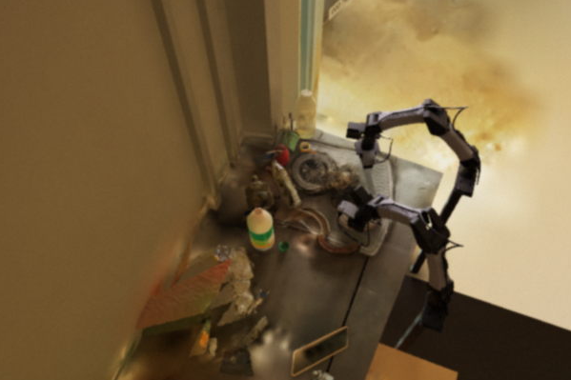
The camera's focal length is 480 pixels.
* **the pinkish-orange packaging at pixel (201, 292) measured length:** 0.35 m
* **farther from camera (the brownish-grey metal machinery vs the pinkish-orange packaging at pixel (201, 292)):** the brownish-grey metal machinery
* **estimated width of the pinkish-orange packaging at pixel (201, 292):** 0.13 m
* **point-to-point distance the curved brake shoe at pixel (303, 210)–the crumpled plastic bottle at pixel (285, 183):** 0.14 m
